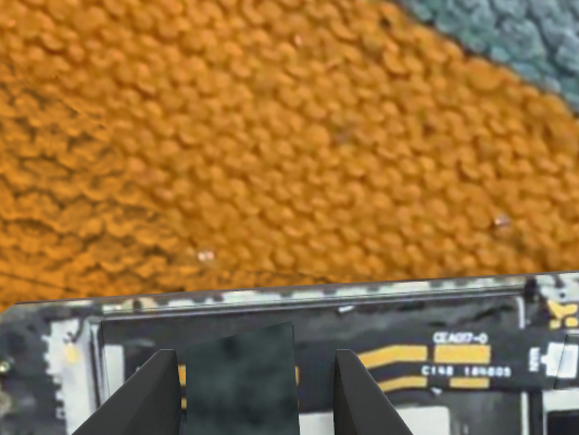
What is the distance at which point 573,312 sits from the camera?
10.8cm

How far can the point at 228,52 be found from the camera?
4.20 inches

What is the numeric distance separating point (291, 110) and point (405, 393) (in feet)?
0.188

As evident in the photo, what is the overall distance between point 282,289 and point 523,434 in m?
0.054

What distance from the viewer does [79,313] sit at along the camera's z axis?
4.27 inches

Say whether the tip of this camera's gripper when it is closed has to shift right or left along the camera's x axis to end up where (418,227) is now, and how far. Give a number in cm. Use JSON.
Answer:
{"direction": "right", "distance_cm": 3.0}

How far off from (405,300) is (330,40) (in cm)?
5.0

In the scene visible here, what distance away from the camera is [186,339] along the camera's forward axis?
109 mm

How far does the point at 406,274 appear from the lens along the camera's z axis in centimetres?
11.1

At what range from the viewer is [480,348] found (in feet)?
0.358

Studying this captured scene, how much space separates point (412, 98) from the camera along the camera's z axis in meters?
0.107

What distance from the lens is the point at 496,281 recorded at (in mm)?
108

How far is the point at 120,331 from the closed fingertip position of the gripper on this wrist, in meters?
0.027

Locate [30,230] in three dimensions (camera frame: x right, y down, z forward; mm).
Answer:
(-49, 2, 110)

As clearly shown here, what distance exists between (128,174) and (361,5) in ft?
0.173

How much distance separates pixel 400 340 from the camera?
10.9 cm

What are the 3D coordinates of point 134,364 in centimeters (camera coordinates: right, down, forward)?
(-2.9, 2.8, 11.0)

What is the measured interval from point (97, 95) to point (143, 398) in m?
0.056

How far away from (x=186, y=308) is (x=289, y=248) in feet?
0.073

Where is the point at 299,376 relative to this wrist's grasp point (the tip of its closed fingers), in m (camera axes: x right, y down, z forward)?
(0.008, 0.001, 0.003)

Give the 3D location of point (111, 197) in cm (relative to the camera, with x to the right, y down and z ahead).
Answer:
(-3.3, -0.4, 10.9)
